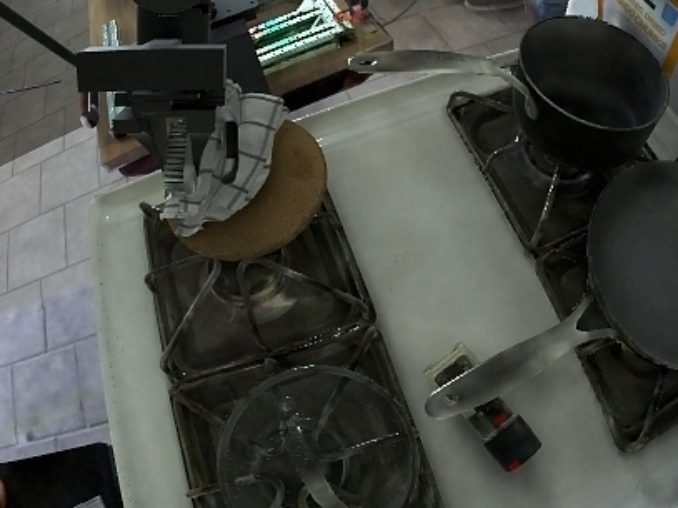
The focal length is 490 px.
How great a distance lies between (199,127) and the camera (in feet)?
1.06

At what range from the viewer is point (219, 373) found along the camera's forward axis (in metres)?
0.46

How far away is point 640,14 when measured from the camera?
423 mm

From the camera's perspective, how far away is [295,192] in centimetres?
48.9

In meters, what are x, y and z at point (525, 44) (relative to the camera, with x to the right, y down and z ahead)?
(0.202, -0.217, 0.459)

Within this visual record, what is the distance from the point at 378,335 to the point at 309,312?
0.271 feet

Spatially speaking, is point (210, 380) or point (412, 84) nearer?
point (210, 380)

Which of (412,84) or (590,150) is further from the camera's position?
(412,84)

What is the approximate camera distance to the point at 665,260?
40.5 cm

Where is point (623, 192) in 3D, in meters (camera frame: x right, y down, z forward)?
(0.280, -0.055, 0.422)

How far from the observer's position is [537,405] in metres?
0.42

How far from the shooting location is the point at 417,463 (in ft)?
1.19

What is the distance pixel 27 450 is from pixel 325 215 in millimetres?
1513

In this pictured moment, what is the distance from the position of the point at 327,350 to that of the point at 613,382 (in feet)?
0.95

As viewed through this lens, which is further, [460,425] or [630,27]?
[630,27]

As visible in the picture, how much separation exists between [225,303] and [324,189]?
161 millimetres

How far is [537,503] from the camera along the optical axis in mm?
378

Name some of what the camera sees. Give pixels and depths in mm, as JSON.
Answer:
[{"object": "glass pot lid", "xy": [324, 435], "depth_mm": 376}]
